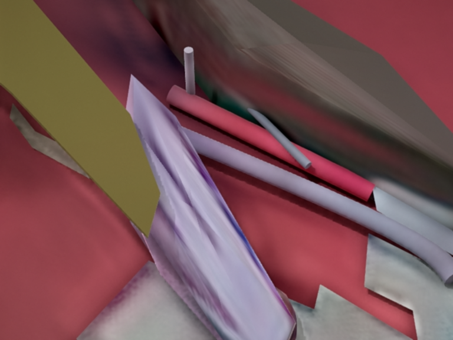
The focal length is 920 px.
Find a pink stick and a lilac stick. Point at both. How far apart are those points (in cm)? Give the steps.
Pink stick: at (330, 173), depth ≈ 60.0 cm
Lilac stick: at (351, 208), depth ≈ 57.5 cm
Difference in the image plane ≈ 2.4 cm
Depth difference = 60.0 - 57.5 = 2.5 cm
Total distance = √(difference in the image plane² + depth difference²) = √(2.4² + 2.5²) = 3.5 cm
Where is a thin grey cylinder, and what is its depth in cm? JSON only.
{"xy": [290, 150], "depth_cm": 59.9}
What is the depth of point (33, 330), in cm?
50.3
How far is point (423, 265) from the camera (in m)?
0.574
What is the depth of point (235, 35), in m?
0.598
